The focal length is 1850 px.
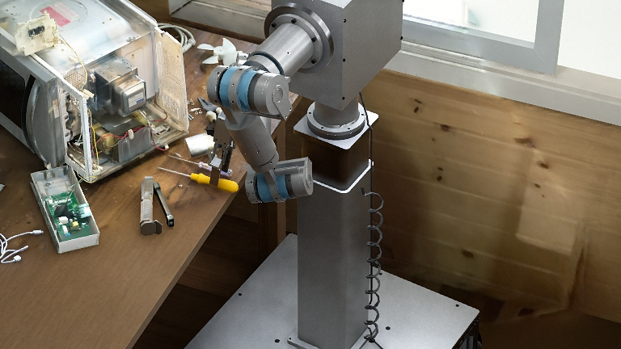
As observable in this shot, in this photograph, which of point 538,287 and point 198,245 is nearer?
point 198,245

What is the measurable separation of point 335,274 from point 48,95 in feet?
2.670

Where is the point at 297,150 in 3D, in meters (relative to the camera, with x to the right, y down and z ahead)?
(-0.038, -0.068, 5.303)

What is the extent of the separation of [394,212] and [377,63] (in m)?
1.207

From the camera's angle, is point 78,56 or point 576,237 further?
point 576,237

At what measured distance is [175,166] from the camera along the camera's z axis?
4572 mm

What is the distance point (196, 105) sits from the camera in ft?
15.602

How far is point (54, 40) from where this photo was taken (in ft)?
14.512

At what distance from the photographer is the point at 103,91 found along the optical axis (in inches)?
175.58

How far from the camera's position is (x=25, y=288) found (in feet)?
13.917

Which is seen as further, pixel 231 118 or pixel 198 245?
pixel 198 245

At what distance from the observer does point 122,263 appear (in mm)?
4305

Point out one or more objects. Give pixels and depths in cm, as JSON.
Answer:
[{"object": "white cable", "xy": [18, 258], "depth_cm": 430.2}, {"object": "cream plastic plate", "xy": [27, 41], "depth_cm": 440.2}, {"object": "yellow handled screwdriver", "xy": [200, 178], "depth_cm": 450.5}, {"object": "white power cord", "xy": [186, 48], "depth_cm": 492.2}, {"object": "white fan blade", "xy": [230, 53], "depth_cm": 488.7}]

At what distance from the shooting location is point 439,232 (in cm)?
528.3

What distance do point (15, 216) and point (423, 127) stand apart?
121.8cm

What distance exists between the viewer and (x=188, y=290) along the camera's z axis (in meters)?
5.326

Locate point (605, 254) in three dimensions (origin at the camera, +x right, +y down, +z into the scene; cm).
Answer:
(80.9, 22.1, 509.4)

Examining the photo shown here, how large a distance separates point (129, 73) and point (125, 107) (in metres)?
0.085
